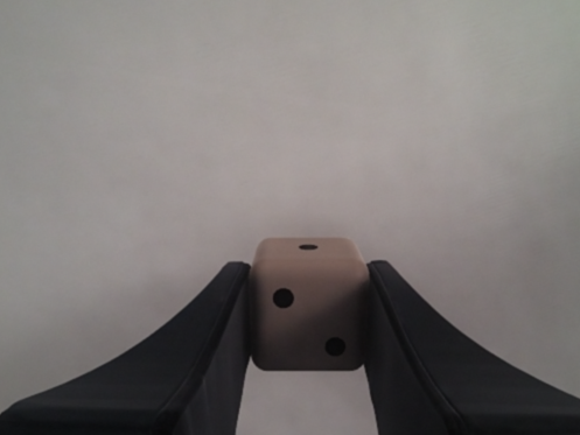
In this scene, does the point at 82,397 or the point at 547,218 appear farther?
the point at 547,218

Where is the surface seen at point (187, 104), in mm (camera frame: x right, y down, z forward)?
(-39, -43, 175)

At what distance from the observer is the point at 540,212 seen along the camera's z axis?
0.185 metres

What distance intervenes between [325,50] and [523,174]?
93 millimetres

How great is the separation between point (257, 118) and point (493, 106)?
0.092m

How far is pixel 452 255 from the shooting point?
0.188 meters

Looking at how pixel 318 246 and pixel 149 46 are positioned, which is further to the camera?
pixel 149 46

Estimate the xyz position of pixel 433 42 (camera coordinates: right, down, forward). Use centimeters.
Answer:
(5.4, -6.6, 17.2)

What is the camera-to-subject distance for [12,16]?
0.553ft

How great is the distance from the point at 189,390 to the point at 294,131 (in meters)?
0.128

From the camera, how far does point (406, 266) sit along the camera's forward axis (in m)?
0.188

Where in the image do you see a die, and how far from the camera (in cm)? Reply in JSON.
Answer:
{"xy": [321, 287], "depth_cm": 11.0}

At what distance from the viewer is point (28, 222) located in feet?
0.598

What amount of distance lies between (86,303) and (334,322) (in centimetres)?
12.2

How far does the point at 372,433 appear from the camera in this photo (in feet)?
0.664

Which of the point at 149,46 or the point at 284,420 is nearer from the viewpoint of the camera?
the point at 149,46

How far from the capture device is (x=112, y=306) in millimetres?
189

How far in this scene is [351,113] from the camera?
17.7 centimetres
